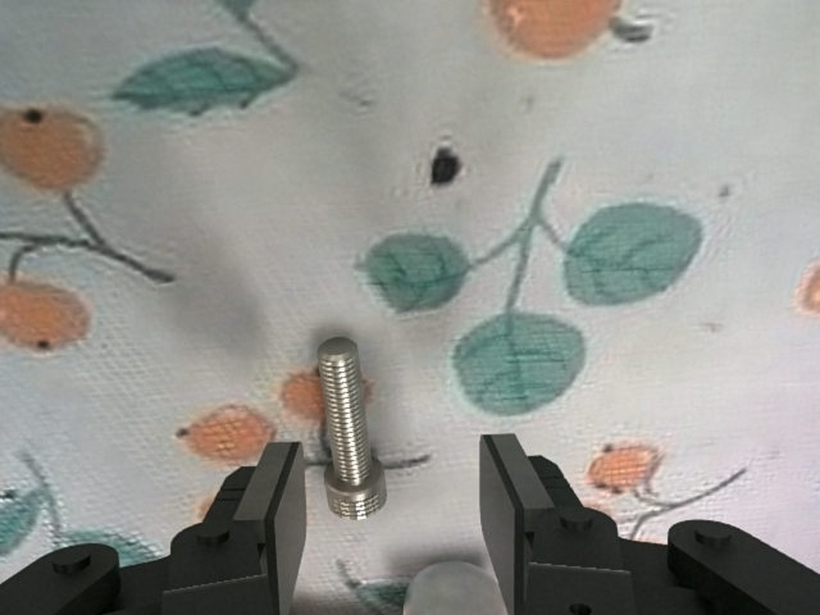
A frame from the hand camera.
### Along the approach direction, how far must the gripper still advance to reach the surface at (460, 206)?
around 0.8 inches

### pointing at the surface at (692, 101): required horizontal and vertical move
right: 2.4 inches, up: 3.1 inches

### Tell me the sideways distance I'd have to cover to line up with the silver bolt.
left: 0.4 inches

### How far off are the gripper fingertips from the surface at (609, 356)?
around 2.8 inches

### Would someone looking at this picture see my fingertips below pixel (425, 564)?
no

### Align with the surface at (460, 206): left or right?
right

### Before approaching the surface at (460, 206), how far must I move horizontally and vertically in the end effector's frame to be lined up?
right: 0.6 inches, up: 2.2 inches

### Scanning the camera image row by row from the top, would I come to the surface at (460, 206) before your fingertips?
yes

